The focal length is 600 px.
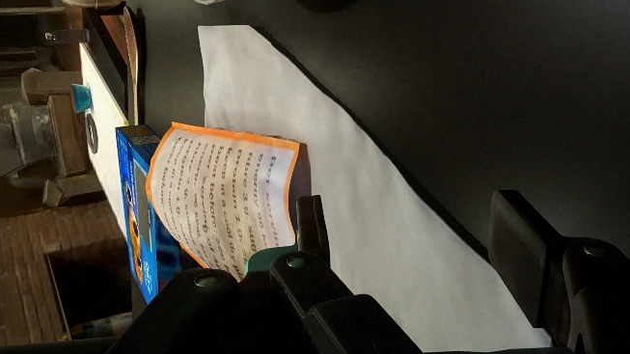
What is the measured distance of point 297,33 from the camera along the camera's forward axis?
37.4 centimetres

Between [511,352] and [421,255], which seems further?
[421,255]

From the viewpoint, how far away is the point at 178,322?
0.103 meters

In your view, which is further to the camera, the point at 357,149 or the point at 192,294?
the point at 357,149

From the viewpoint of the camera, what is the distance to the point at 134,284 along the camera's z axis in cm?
98.1

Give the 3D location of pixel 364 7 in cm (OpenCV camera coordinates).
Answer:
(2.5, -8.6, 30.9)

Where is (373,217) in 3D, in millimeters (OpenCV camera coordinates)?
(32, 22, 327)

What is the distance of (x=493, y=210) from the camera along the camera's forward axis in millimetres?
170

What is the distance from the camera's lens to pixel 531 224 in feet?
0.472

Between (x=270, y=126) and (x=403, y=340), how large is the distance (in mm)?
340

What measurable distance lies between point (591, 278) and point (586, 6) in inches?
4.71

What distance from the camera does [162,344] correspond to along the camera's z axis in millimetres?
97

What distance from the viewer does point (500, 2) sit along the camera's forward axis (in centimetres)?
23.2

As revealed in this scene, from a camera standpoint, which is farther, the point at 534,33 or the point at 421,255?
the point at 421,255

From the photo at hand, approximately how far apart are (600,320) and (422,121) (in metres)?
0.194

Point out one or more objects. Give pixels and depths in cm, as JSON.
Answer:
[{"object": "wooden spoon", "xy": [137, 61], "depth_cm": 69.3}]

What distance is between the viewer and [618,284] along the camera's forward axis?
114 millimetres

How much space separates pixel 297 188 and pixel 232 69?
109 mm
